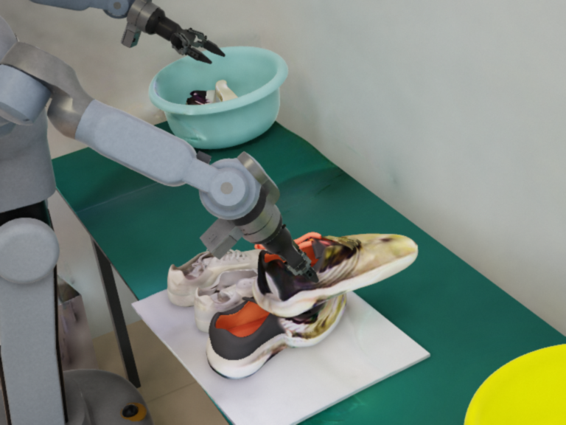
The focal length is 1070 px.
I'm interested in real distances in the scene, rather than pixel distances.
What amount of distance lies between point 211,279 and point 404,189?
72.3cm

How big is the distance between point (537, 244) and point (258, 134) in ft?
2.719

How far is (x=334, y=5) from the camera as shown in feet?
8.835

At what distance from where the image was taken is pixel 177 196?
2.575 metres

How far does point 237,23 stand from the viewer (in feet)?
10.332

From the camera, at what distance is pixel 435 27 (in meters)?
2.296

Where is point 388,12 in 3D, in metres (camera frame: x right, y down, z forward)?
(0.242, -0.457, 2.456)

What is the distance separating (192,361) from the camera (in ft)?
6.609

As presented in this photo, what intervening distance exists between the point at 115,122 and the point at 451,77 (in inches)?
36.90

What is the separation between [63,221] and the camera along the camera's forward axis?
3154 mm

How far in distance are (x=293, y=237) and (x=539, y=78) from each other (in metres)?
0.644

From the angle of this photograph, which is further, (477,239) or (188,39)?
(188,39)

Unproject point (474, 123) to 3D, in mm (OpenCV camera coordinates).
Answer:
(407, -189, 2287)

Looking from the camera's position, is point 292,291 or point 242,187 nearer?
point 242,187

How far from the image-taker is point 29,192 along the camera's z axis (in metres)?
2.216

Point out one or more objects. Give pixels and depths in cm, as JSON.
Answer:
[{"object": "white mat", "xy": [350, 370], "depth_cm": 193.5}]

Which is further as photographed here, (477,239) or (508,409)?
(477,239)

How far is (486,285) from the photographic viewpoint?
6.935 feet
